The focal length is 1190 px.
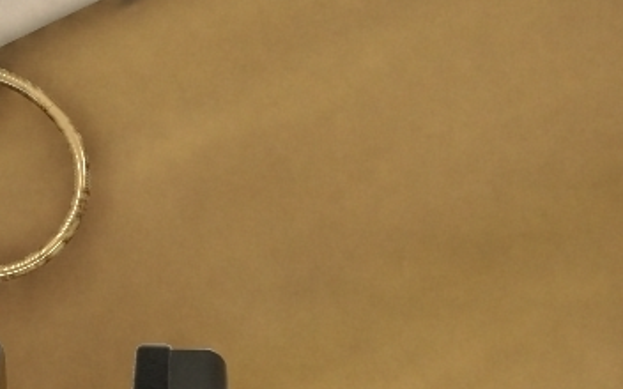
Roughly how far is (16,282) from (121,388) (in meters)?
0.026

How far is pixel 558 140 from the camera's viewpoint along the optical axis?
0.222 metres

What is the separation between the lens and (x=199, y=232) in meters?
0.210

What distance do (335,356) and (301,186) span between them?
0.031m

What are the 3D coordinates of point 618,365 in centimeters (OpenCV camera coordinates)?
(5.4, 3.0, 21.8)

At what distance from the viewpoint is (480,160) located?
220 millimetres

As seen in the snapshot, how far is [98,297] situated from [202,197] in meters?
0.026

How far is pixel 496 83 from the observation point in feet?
0.730

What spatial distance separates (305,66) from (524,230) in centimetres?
4.9

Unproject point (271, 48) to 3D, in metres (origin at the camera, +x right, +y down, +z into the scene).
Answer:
(-0.007, -0.026, 0.218)

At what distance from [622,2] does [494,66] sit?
26mm

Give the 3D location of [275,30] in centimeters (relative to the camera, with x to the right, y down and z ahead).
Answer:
(-0.7, -3.0, 21.9)

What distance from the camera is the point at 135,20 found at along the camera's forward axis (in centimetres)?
21.5

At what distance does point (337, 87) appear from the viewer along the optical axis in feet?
0.718

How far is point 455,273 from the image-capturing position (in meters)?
0.216

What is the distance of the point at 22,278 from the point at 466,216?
0.261 feet

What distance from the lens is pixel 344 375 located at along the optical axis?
0.210 metres

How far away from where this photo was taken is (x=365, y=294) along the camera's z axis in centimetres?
21.3
